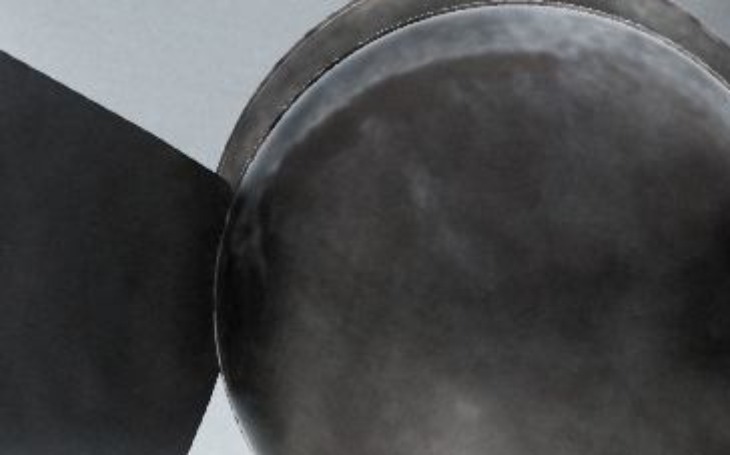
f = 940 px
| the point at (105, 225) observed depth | 6 centimetres. |
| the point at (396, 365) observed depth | 7 centimetres. |
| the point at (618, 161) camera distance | 6 centimetres. |
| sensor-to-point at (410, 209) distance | 6 centimetres. |
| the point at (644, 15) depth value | 8 centimetres. |
